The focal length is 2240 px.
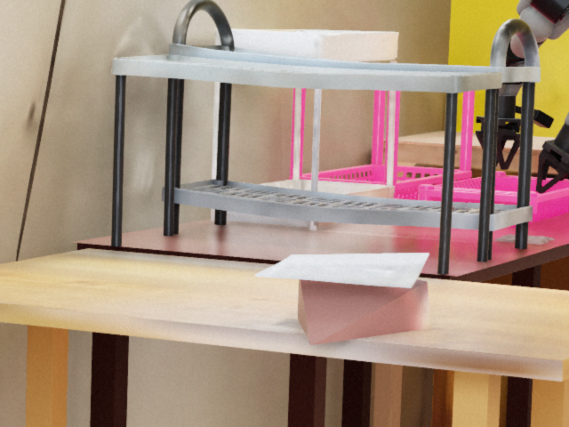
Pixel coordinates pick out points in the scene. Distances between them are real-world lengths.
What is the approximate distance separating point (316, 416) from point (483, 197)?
43.5 cm

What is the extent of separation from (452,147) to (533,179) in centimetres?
110.4

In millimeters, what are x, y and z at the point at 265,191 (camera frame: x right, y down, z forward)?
(-33, -38, 3907)

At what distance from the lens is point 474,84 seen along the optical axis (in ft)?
11.073

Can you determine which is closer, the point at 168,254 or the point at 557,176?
the point at 168,254

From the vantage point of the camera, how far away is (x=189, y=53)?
373.1 centimetres

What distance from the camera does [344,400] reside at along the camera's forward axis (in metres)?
4.665

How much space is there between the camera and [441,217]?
10.980 feet

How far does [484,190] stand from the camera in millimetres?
3516

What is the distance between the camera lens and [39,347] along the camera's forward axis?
332.7cm

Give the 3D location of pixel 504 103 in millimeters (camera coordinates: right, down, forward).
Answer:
(438, -218, 4458)

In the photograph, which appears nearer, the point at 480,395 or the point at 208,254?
the point at 480,395

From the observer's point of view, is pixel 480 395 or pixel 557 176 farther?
pixel 557 176

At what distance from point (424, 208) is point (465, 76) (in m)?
0.477

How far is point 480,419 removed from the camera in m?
2.715

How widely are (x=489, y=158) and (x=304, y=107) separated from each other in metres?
0.880

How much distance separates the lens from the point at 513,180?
14.513 ft
